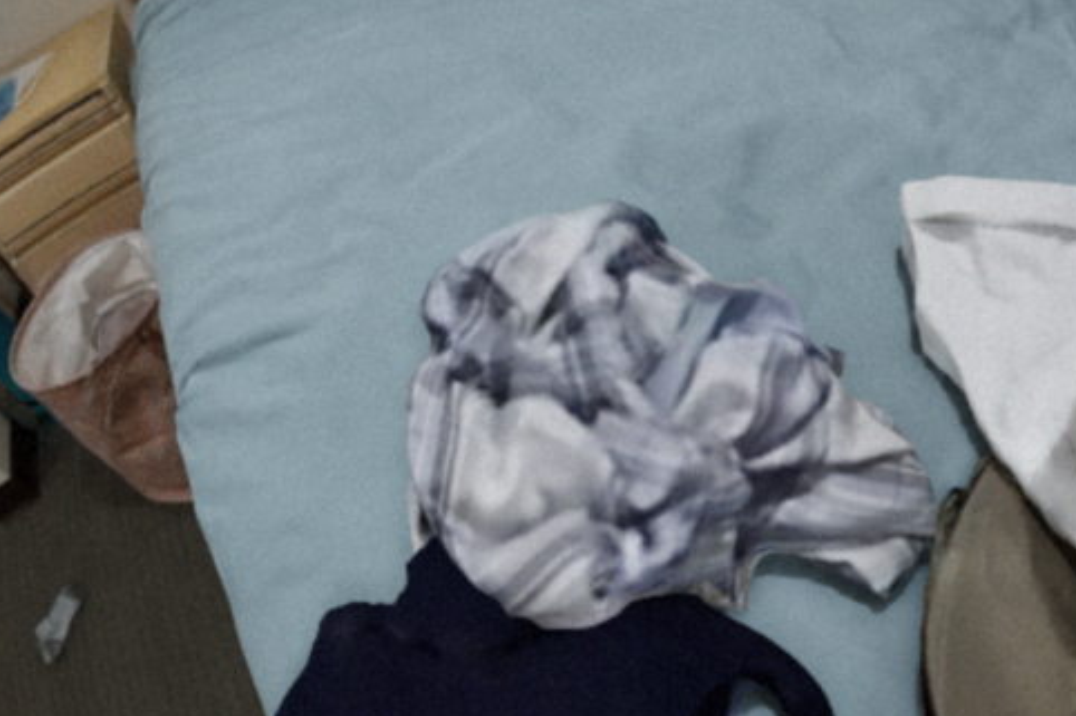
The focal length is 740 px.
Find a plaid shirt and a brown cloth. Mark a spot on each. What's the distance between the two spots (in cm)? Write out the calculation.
Plaid shirt: pixel (628, 369), depth ≈ 34.1 cm
Brown cloth: pixel (985, 683), depth ≈ 31.9 cm
Gap in the image plane ≈ 23.2 cm
Depth gap = 34.1 − 31.9 = 2.2 cm
Total distance = √(gap in the image plane² + depth gap²) = √(23.2² + 2.2²) = 23.3 cm
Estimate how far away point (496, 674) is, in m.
0.299
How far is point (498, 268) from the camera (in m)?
0.365
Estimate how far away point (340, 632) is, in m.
0.338
